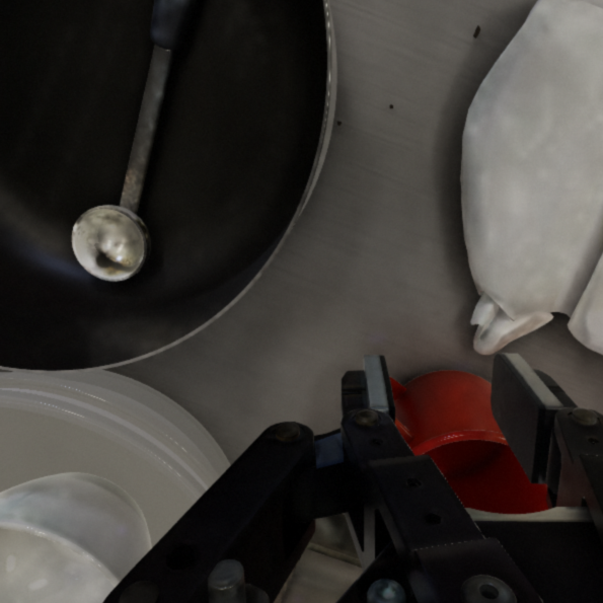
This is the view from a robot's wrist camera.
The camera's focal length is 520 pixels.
Prompt: What is the full left/right, up/down, forward/back move of the jaws toward the metal scoop at 121,241?
Response: 160 millimeters left, 16 millimeters up and 146 millimeters forward, gripper frame.

Prompt: How distant is the point at 486,182 from the gripper fingertips?
Response: The fingertips are 140 millimeters from the point at 486,182.

Prompt: Figure out if the end effector must move up or down in its own image frame to point at the point at 318,4.
Response: Should be up.

Prompt: What direction, left or right, puts the gripper in line with the point at 318,4?
Response: Left.

